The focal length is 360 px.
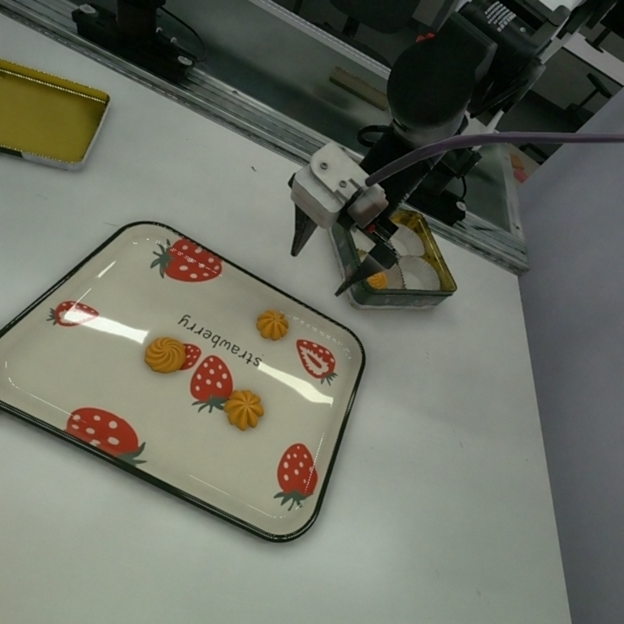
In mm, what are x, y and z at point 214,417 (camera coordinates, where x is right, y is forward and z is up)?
(-105, 389, -114)

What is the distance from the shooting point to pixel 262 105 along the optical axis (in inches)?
28.74

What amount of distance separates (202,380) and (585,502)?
0.55 m

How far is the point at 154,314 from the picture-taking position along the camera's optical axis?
1.388 feet

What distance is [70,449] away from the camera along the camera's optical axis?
1.092 ft

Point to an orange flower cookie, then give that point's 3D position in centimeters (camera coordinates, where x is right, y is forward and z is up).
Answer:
[245, 413], at (-7.1, 38.7, -11.0)

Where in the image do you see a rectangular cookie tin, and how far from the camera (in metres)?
(416,222), 0.656 metres

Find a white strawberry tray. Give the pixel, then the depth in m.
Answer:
[76, 366], 0.366 m

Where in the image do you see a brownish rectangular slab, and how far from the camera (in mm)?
(358,90), 912 mm

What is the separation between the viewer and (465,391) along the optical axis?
545 mm

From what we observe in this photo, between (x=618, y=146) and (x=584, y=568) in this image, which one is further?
(x=618, y=146)

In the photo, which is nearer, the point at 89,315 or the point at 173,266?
the point at 89,315

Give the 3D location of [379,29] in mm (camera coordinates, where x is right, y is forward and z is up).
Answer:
(335, 1777, 1393)

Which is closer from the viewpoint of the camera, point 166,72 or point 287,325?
point 287,325

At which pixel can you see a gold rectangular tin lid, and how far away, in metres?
(44, 114), 0.516 metres

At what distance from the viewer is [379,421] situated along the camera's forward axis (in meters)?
0.47

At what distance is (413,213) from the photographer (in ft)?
2.11

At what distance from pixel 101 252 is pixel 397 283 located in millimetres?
415

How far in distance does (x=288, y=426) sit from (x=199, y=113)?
59.7 cm

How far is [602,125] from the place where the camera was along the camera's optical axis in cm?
77.3

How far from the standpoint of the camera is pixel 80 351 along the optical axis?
374 millimetres

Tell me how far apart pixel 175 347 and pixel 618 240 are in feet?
2.41
